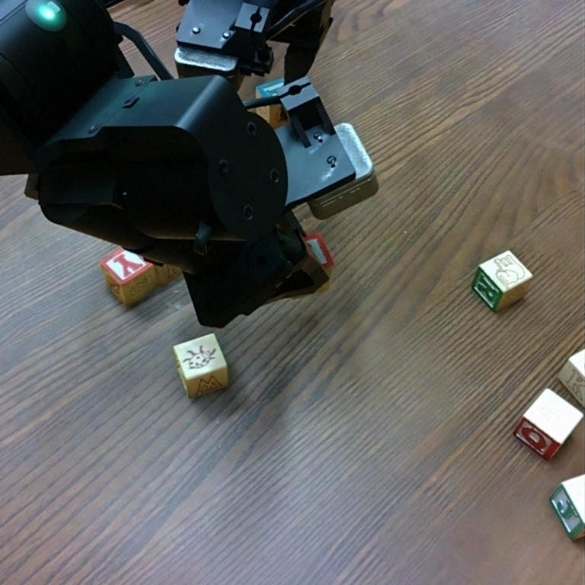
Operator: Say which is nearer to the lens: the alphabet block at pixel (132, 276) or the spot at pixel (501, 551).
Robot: The spot at pixel (501, 551).
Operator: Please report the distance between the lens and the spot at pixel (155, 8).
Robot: 82.2 cm.
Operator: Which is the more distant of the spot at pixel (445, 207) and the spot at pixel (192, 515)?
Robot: The spot at pixel (445, 207).
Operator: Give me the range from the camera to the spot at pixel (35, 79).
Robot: 33.2 cm.
